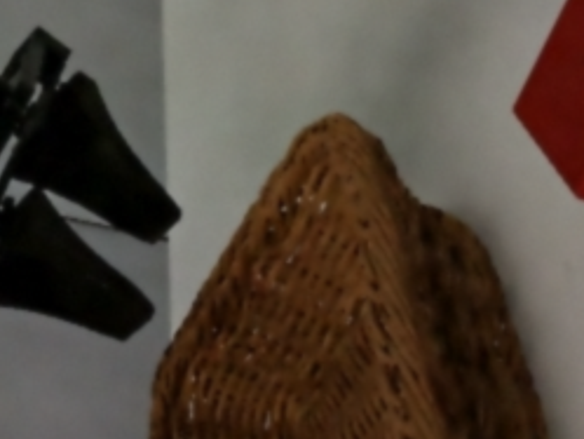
1. Camera-to-point at (137,196) range (mm)?
about 571 mm
2. how far the point at (512,313) from the point at (216,5)
Measure in mm.
about 442 mm
3. Along the viewing direction, how far away is the point at (512,313) (mm)?
about 472 mm
4. Please report the distance between the lens and the point at (411,419). Measure in mm.
about 388 mm
5. What depth would a depth sensor at the camera report for the point at (575,235) (mm)?
about 447 mm
6. Compare the point at (216,5) with the point at (287,379): which one is closer to the camera?
the point at (287,379)
7. What's the depth of the point at (355,97) in this frame (mm)?
about 631 mm
8. Tell me the distance between the point at (287,379) and the point at (575,235). Measure in mm.
about 170 mm
